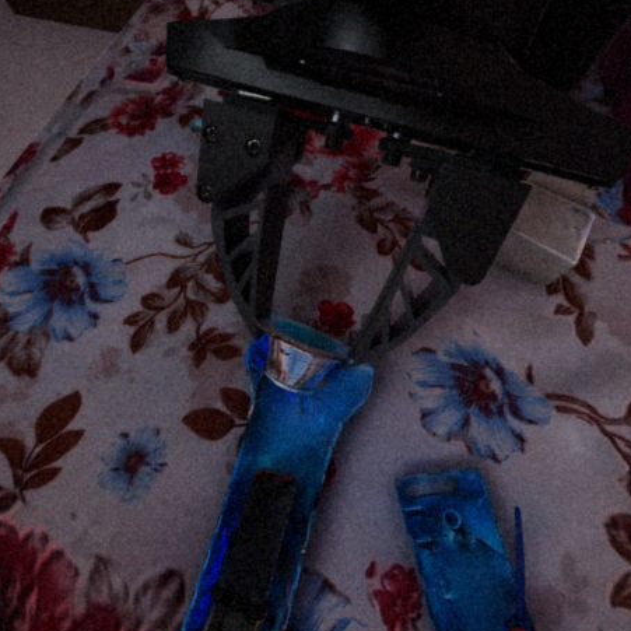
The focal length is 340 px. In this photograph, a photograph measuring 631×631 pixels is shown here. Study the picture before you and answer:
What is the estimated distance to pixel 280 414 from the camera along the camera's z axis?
170 millimetres

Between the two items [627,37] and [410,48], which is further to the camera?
[627,37]

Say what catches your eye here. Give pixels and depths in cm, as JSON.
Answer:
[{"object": "blue flashlight housing", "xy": [440, 508], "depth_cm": 15.4}, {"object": "black rectangular block", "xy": [262, 535], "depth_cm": 12.6}, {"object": "small round cup", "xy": [294, 365], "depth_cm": 14.8}]

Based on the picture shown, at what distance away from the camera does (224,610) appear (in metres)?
0.13

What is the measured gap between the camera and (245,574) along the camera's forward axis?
0.396 ft

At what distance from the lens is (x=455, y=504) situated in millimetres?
160

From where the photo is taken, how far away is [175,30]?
0.12 metres

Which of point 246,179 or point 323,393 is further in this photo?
point 323,393

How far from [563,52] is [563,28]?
0.01m

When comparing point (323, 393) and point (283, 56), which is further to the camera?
point (323, 393)

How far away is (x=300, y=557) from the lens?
134 mm

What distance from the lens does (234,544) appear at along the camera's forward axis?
0.407ft

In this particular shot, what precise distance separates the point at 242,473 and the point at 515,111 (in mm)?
165

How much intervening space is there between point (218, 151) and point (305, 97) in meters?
0.03

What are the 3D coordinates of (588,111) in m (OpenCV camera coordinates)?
(0.073, -0.055, 0.097)

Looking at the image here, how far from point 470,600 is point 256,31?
22.6cm

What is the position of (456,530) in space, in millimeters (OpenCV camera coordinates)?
(64, 99, 155)

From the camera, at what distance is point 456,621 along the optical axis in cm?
14.1
